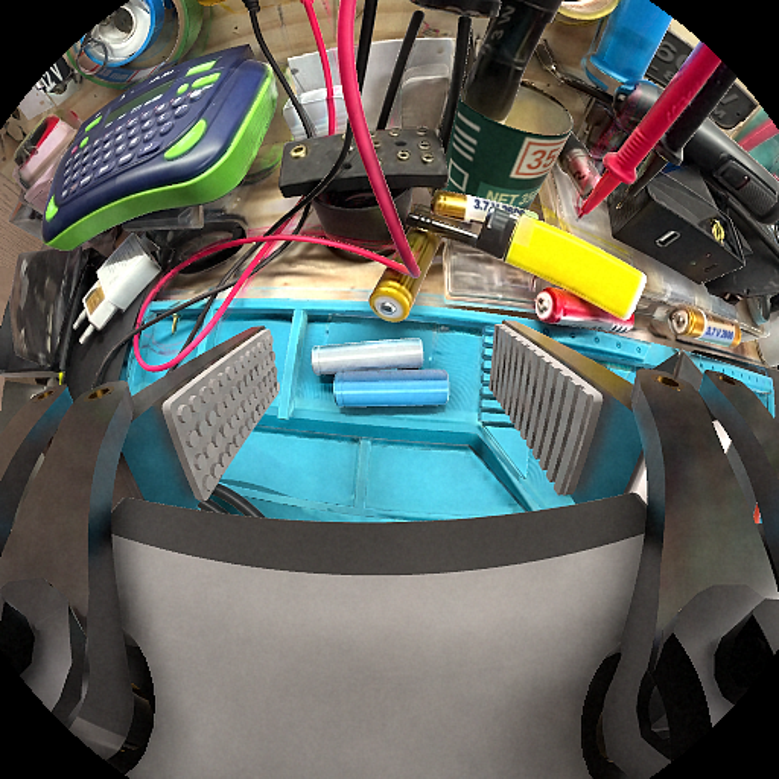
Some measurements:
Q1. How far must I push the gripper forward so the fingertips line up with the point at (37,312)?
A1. The point at (37,312) is 0.058 meters ahead.

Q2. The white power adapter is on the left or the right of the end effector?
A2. Hmm, left.

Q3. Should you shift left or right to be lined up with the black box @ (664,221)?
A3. Easy: right.

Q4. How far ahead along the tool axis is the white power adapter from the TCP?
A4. 0.049 meters forward.

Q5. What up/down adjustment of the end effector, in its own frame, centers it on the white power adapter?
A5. Target offset 0.039 meters up.

